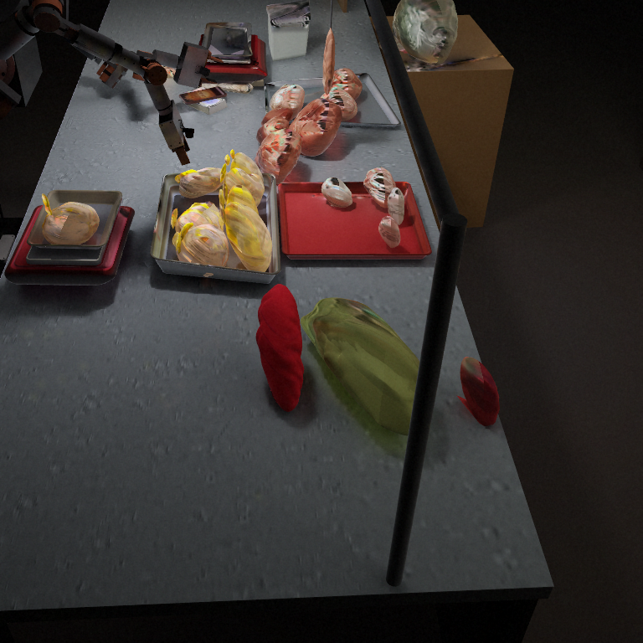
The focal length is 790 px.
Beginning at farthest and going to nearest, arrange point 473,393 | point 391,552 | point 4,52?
point 4,52, point 473,393, point 391,552

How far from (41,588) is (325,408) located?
2.348ft

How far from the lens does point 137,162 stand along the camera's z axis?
8.898ft

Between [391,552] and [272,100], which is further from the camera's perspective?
[272,100]

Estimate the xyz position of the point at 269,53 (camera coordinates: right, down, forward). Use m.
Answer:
(-0.230, -1.178, 3.484)

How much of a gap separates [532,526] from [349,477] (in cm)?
39.0

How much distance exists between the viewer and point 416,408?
1.203 meters

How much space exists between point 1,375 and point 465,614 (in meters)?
1.306

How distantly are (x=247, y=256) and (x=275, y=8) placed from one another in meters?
1.708

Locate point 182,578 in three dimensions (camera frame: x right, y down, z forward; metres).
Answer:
(-0.265, 0.487, 1.508)

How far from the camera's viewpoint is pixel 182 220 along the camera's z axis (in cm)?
231.7

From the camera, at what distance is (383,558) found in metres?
1.555

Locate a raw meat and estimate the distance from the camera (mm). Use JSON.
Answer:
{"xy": [276, 150], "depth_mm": 2576}

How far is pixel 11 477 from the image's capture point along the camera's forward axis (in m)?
1.674

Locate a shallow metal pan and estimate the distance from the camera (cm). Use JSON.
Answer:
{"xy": [234, 33], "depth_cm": 325.9}

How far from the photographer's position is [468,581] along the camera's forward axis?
4.999 feet

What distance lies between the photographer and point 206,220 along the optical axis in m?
2.288

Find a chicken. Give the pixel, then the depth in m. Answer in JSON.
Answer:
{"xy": [206, 177], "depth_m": 2.460}

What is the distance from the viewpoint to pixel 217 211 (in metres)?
2.326

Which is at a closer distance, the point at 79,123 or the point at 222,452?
the point at 222,452
